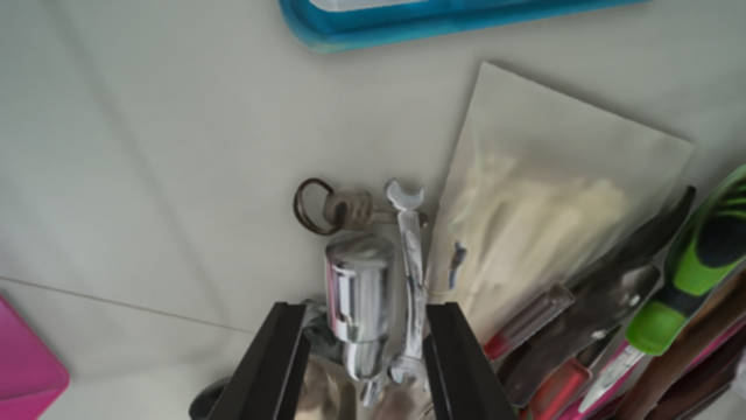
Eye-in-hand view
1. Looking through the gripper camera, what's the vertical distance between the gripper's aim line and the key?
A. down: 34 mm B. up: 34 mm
B.
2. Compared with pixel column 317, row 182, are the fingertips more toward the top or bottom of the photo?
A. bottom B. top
A.
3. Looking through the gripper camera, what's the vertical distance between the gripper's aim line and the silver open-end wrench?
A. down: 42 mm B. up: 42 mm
B.
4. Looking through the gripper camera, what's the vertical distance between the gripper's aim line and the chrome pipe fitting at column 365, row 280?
up: 16 mm
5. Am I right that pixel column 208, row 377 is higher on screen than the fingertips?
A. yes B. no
B.
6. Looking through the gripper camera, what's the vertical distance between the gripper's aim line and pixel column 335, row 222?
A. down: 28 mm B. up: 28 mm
B.
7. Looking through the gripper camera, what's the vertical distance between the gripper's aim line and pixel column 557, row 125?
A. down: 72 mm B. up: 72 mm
B.
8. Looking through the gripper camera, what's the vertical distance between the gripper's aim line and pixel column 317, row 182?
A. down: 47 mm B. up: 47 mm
B.
